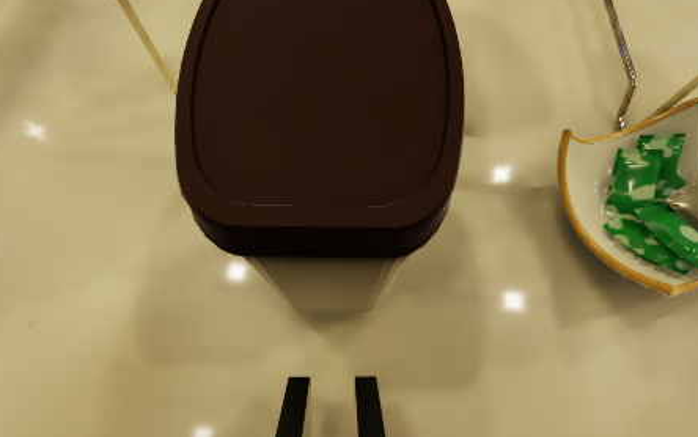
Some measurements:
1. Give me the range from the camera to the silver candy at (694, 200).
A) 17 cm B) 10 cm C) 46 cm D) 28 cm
A
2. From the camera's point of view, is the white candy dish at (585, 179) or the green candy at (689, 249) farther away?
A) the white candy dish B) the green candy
A
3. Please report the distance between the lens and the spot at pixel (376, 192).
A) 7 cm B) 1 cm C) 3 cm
A
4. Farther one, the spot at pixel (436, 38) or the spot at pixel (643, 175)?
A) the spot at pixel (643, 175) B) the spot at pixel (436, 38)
A
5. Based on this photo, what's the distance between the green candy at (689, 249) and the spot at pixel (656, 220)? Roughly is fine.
2 cm
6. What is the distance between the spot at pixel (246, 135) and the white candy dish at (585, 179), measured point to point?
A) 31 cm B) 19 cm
B
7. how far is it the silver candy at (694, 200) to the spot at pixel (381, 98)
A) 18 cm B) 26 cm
A
